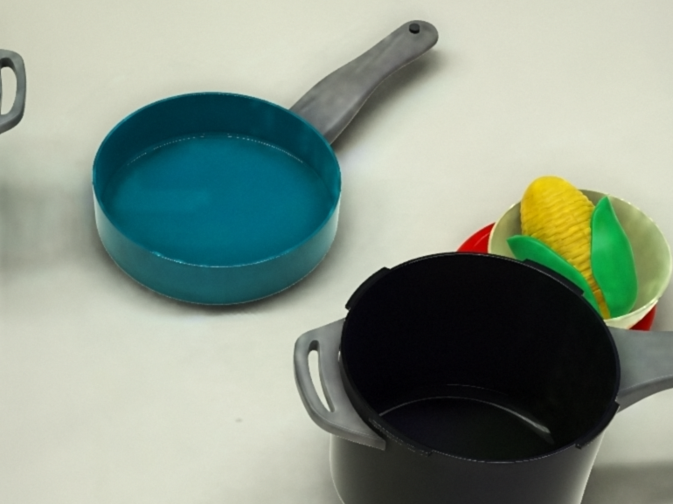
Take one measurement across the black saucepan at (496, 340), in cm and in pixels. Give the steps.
Physical size ~ 11.4 cm
Edges: (431, 254), (592, 466)
Size in the image = sqrt((592 - 431)**2 + (466 - 254)**2) = 266 px
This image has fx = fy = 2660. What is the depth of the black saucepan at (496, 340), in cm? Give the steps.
Depth = focal length * physical size / size in the image = 2660 * 11.4 / 266 = 114.0 cm
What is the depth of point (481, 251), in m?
1.21
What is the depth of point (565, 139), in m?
1.28
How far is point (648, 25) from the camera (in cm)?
134.5
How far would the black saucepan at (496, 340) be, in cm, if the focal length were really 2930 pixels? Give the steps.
Depth = focal length * physical size / size in the image = 2930 * 11.4 / 266 = 125.6 cm
